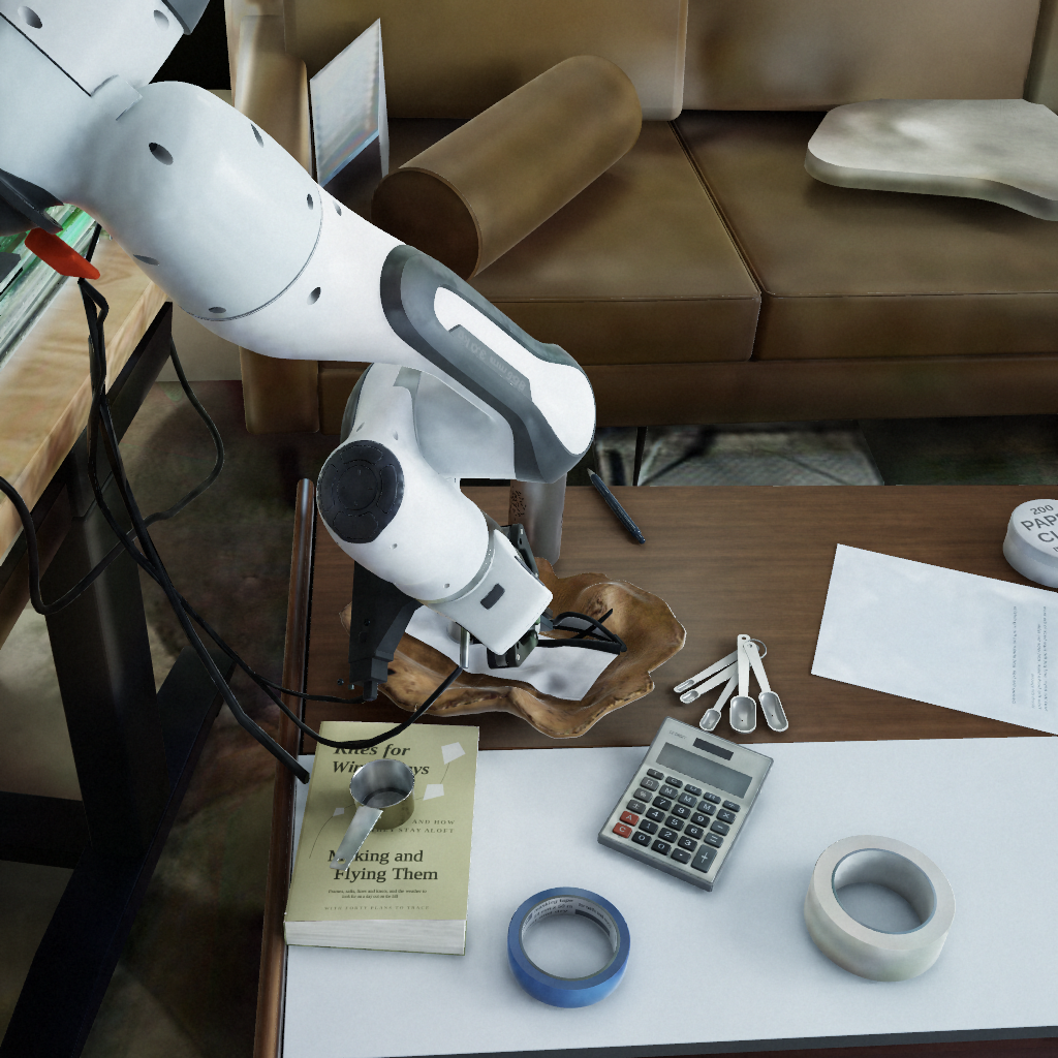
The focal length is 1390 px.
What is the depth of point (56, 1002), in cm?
133.8
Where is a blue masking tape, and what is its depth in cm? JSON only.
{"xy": [522, 924], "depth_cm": 107.4}
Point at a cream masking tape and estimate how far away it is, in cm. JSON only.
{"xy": [847, 953], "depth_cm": 107.3}
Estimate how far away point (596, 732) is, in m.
1.272
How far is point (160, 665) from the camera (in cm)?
186.9
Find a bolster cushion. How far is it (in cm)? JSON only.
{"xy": [589, 123], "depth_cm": 200.1}
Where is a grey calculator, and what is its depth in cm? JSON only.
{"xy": [691, 797], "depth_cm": 119.5}
